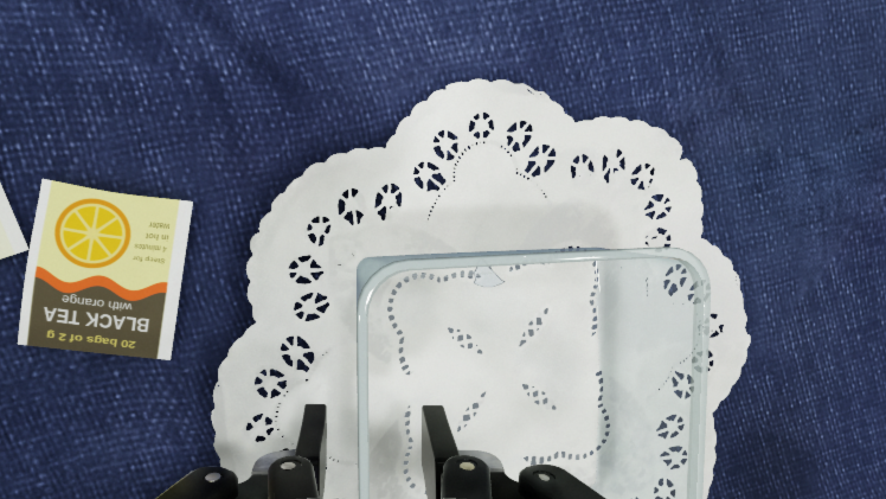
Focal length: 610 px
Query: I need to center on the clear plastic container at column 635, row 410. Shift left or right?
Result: Measured against the claw, the clear plastic container at column 635, row 410 lies right.
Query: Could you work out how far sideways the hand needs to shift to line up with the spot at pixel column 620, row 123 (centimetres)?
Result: The off-center distance of the spot at pixel column 620, row 123 from the gripper centerline is 11.1 centimetres to the right.
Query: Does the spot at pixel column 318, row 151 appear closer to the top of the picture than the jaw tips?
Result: Yes.
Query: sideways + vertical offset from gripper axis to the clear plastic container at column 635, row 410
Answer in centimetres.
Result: In the gripper's own frame, pointing the fingers straight at the clear plastic container at column 635, row 410 calls for a shift of 11.3 centimetres to the right and 1.6 centimetres down.
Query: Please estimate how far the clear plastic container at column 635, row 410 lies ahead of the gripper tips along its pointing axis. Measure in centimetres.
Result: The fingertips would come level with the clear plastic container at column 635, row 410 after a forward move of 5.4 centimetres.
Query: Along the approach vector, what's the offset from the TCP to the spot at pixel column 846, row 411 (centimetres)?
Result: The approach depth from the fingertips to the spot at pixel column 846, row 411 is about 10.7 centimetres.
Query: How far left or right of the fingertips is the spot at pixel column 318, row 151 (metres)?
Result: The sideways correction needed to align the end effector with the spot at pixel column 318, row 151 is 0.022 metres to the left.
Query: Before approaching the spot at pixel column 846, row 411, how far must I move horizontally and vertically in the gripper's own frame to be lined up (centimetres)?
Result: The in-plane displacement from the gripper axis to the spot at pixel column 846, row 411 amounts to 24.6 centimetres to the right and 4.1 centimetres down.
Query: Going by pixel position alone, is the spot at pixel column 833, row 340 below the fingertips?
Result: No.
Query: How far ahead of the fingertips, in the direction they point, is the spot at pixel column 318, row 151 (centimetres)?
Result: The gripper's remaining advance to be level with the spot at pixel column 318, row 151 is 5.4 centimetres.
